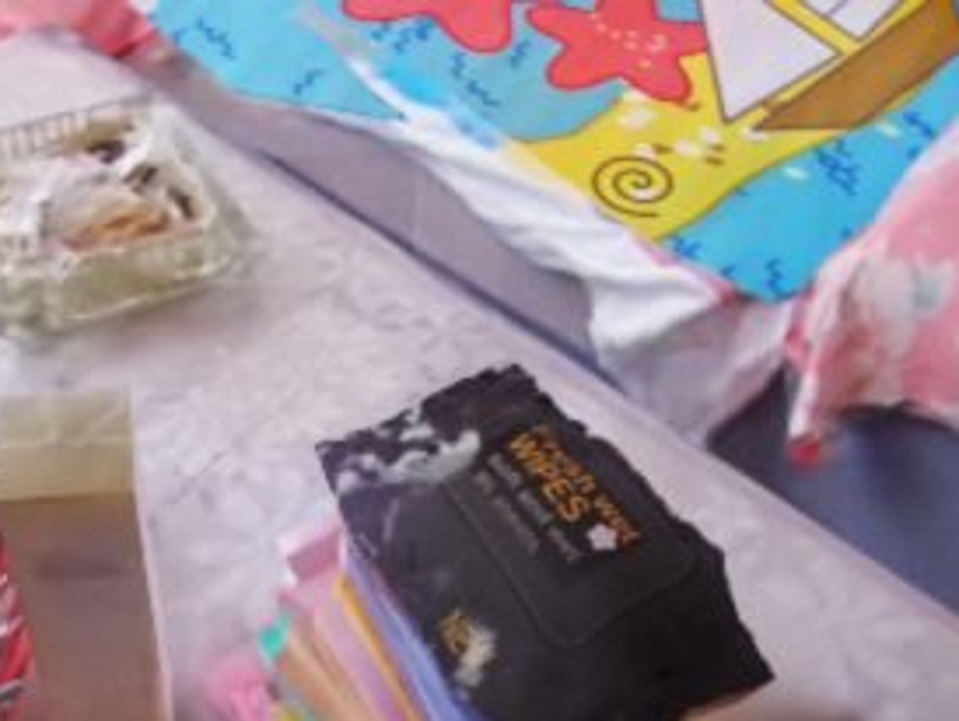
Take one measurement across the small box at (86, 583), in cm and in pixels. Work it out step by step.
True span ≈ 5.4 cm
Edges: (14, 593), (156, 574)
Span in pixels = √((156 − 14)² + (593 − 574)²) = 143 px
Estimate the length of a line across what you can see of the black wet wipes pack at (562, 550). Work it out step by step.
True span ≈ 11.1 cm
Edges: (420, 644), (654, 490)
Span in pixels = √((654 − 420)² + (644 − 490)²) = 280 px
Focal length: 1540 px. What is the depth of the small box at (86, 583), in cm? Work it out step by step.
Depth = focal length × true span ÷ span in pixels = 1540 × 5.4 ÷ 143 = 58.2 cm
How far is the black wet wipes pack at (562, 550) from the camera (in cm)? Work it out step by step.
Depth = focal length × true span ÷ span in pixels = 1540 × 11.1 ÷ 280 = 61.0 cm
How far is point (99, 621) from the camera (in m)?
0.599
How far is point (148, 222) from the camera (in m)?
0.905
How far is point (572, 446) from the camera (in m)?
0.613
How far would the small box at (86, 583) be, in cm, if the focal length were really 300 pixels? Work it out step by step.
Depth = focal length × true span ÷ span in pixels = 300 × 5.4 ÷ 143 = 11.3 cm
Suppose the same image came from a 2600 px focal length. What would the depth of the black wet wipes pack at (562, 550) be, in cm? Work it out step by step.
Depth = focal length × true span ÷ span in pixels = 2600 × 11.1 ÷ 280 = 103.1 cm
